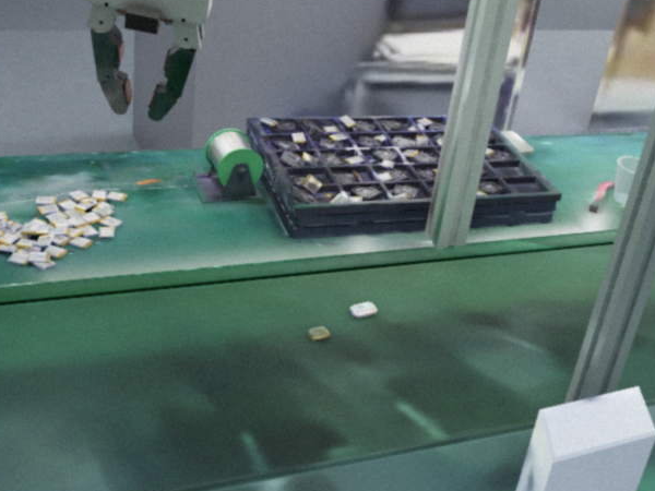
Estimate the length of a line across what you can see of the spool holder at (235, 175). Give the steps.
Real size ≈ 11.2 cm
Edges: (222, 129), (227, 201)
Apparent size = √((227 − 222)² + (201 − 129)²) = 72 px
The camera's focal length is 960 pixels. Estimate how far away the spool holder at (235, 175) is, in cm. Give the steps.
Depth = focal length × real size ÷ apparent size = 960 × 11.2 ÷ 72 = 149.3 cm
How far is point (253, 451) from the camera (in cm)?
101.5
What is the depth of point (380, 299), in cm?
129.6
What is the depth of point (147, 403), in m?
1.05
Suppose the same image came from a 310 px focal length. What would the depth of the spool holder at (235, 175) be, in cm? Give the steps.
Depth = focal length × real size ÷ apparent size = 310 × 11.2 ÷ 72 = 48.2 cm
